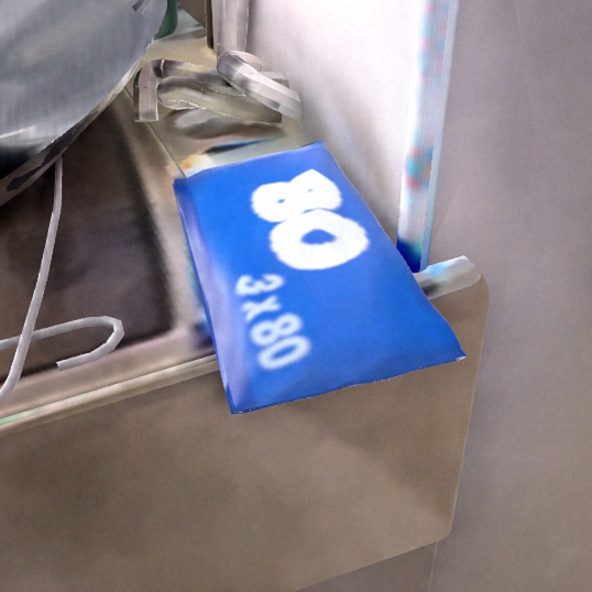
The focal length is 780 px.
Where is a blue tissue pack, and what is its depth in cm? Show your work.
Pixel: (263, 294)
Endpoints: (201, 298), (396, 248)
Size in pixels = √((396 − 201)² + (298 − 248)²) = 201 px
True size ≈ 6.4 cm
Depth = focal length × true size ÷ size in pixels = 780 × 6.4 ÷ 201 = 24.8 cm
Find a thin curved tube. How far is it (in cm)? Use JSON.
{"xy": [35, 302], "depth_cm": 24.7}
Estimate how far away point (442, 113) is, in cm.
24.3
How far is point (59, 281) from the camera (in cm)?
28.4
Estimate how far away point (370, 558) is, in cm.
31.2
